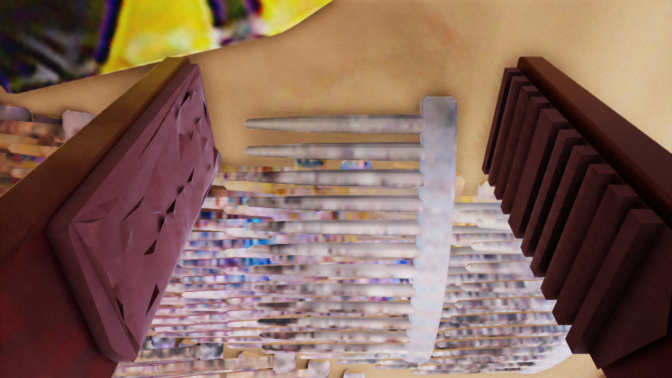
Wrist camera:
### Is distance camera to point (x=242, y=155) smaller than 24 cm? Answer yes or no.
yes

